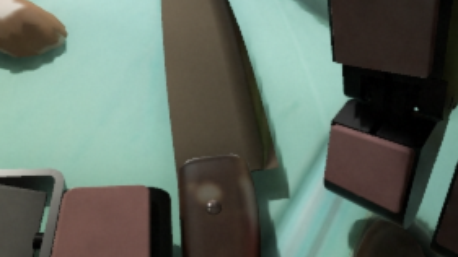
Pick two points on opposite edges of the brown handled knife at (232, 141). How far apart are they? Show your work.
Real size ≈ 3.7 cm
Opposite edges: (173, 146), (271, 138)
Apparent size = √((271 - 173)² + (146 - 138)²) = 98 px
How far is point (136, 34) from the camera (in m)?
0.144
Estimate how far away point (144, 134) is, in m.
0.118
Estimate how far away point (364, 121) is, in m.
0.088
